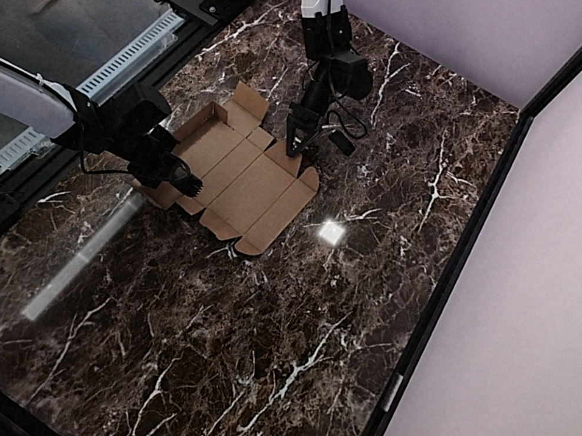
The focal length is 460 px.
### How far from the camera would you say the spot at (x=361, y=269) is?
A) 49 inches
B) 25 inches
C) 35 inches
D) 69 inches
C) 35 inches

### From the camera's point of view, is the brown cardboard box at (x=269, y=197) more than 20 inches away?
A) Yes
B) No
A) Yes

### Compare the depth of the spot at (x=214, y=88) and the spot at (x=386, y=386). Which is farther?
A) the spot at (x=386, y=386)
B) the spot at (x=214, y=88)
B) the spot at (x=214, y=88)

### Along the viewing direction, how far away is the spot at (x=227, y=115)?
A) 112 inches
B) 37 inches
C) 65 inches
B) 37 inches

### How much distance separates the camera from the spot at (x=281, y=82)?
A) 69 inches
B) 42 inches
B) 42 inches

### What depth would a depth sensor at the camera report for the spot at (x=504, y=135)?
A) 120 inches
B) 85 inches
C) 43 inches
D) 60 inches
C) 43 inches

